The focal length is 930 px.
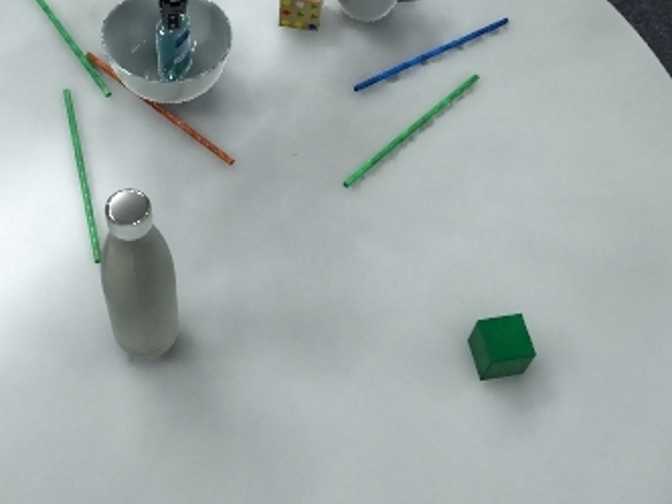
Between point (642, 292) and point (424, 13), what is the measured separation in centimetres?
47.5

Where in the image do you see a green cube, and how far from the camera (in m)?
(496, 339), 0.961 m

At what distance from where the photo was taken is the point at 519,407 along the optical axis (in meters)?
0.98

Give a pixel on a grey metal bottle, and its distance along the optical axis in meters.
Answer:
(138, 288), 0.822 meters

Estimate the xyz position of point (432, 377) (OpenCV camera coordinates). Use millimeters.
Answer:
(101, 132, 986)

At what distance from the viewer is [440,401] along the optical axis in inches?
38.30

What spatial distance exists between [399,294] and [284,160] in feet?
0.72

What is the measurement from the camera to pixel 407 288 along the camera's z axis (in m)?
1.04

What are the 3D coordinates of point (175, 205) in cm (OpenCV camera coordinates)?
(-18.6, -5.4, 106.4)

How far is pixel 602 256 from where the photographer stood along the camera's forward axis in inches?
42.69

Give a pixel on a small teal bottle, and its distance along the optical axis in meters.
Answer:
[169, 43], 1.080 meters

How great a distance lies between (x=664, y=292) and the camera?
106.7cm

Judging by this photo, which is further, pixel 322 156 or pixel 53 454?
pixel 322 156

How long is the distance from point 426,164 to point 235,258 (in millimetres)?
265

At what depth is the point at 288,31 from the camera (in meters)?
1.22

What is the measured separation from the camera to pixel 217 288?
1.01 meters

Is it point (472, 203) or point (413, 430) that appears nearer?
point (413, 430)

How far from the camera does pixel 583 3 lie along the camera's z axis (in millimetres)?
1295

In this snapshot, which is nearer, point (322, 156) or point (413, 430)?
point (413, 430)

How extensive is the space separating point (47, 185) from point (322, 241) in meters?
0.33
